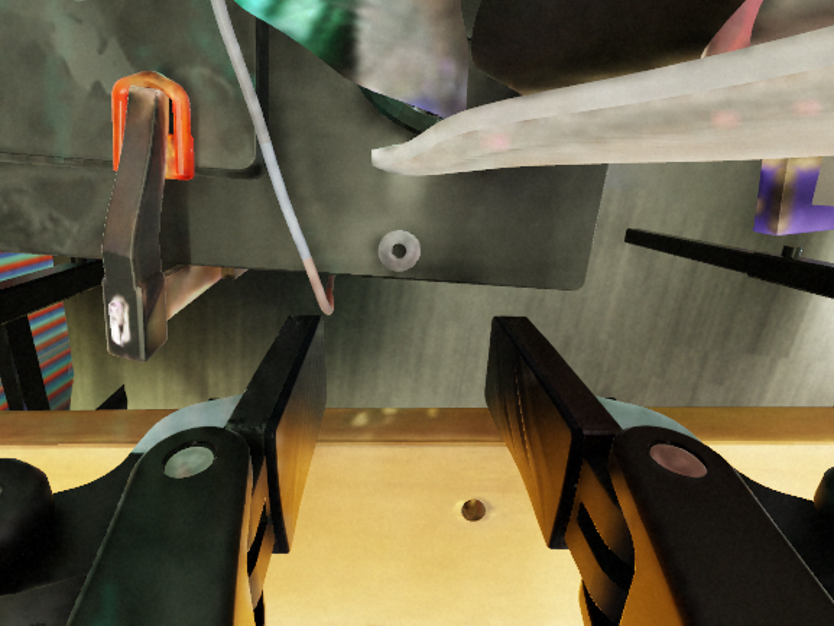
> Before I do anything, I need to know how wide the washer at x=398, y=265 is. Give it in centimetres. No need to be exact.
Approx. 2 centimetres.
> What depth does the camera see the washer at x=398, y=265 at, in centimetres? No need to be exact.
Approx. 19 centimetres.
